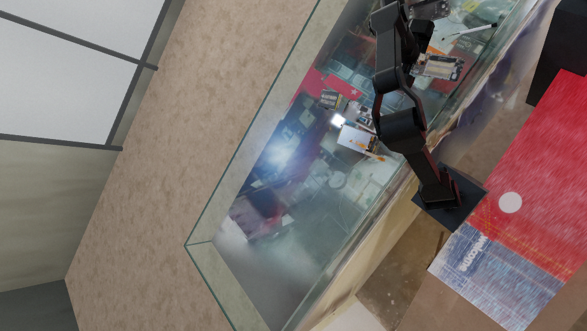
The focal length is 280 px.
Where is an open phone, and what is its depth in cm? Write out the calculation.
Pixel: (449, 64)
Opposite edges: (435, 78), (440, 54)
Size in the image = sqrt((440 - 435)^2 + (78 - 54)^2) = 25 px
Physical size ≈ 7.1 cm
Distance = focal length * physical size / size in the image = 280 * 7.1 / 25 = 79.5 cm
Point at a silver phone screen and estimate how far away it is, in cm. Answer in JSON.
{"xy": [358, 136], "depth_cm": 92.4}
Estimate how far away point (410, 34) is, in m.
0.64
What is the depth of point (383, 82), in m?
0.48
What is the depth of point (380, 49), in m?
0.53
